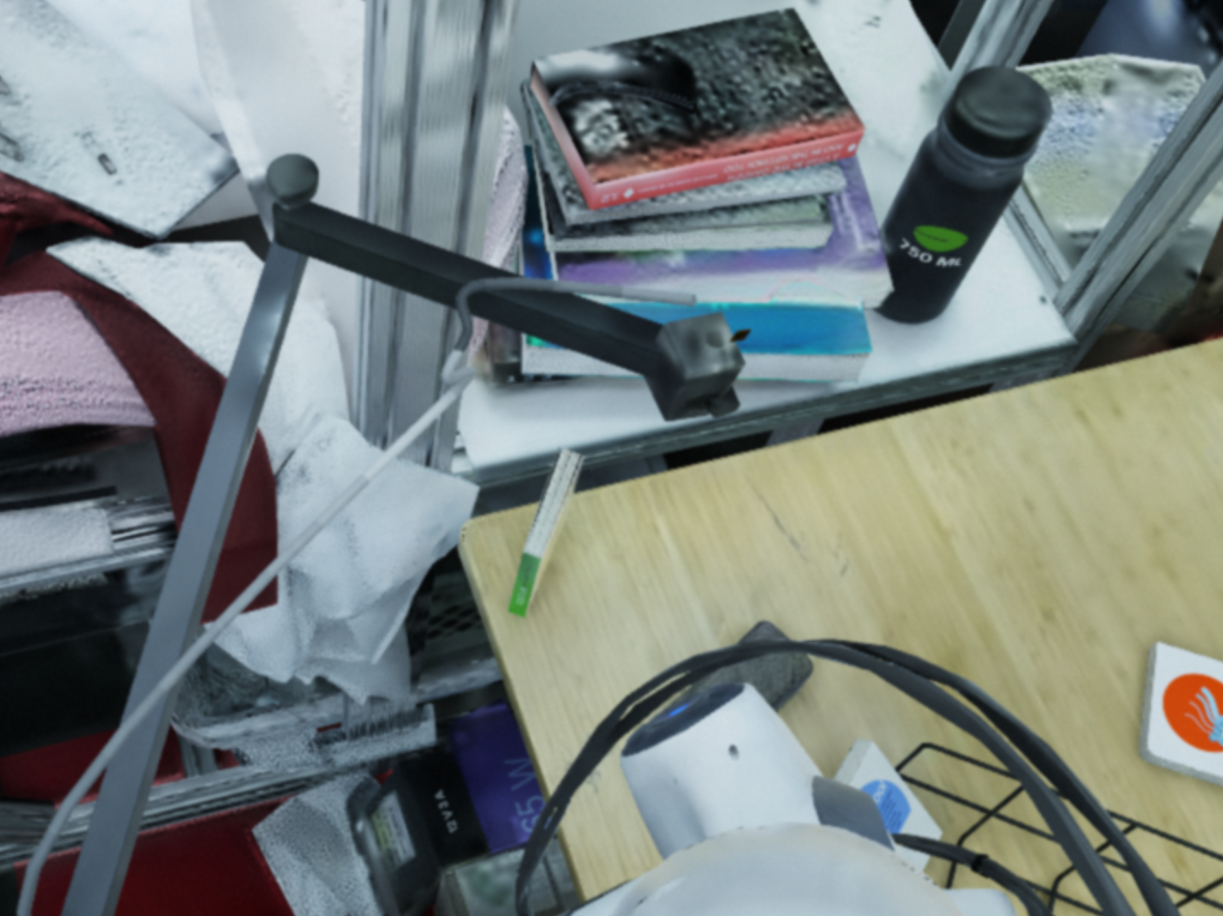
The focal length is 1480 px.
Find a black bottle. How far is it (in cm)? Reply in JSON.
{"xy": [994, 141], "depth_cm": 110.3}
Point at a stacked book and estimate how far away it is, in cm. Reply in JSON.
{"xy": [752, 130], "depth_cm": 117.5}
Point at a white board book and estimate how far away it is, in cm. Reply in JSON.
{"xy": [1208, 709], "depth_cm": 105.6}
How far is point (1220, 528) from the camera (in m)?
1.143
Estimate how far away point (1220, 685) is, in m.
1.065
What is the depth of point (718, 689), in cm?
70.1
